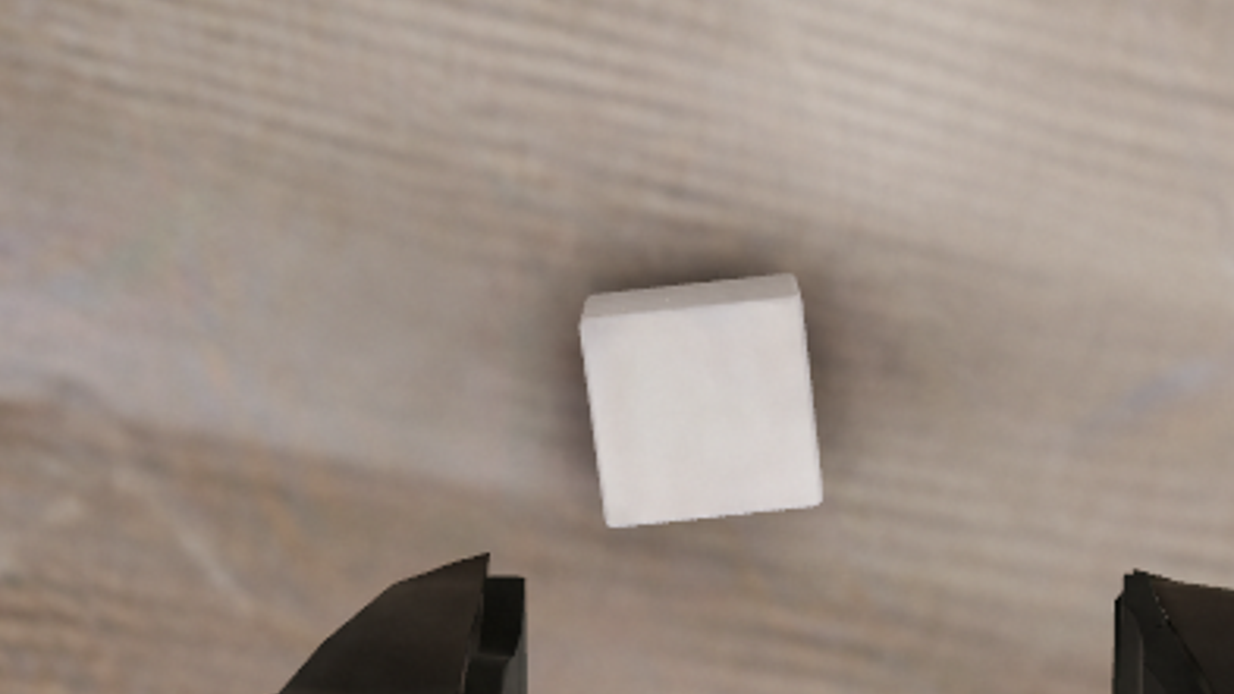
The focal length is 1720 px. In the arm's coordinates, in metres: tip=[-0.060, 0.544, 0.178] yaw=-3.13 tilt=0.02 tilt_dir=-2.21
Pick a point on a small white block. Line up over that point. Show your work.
Small white block: pixel (667, 384)
Going straight down, the gripper lands at: (776, 413)
Offset right in the image ≈ -0.015 m
Offset up in the image ≈ 0.004 m
Image right, in the arm's axes = (cos(yaw), sin(yaw)) = (cos(-3.13), sin(-3.13)) = (-1.000, -0.012)
Image up, in the arm's axes = (-sin(yaw), cos(yaw)) = (0.012, -1.000)
Move = offset right × image right + offset up × image up = -0.015 × (-1.000, -0.012) + 0.004 × (0.012, -1.000) = (0.015, -0.004) m
New position = tip + move = (-0.060, 0.544) + (0.015, -0.004) = (-0.045, 0.540) m
Distance to move = √(0.015² + (-0.004)²) = 0.016 m
Lined up before moving (within 0.02 m)? 0.016 < 0.02, so yes
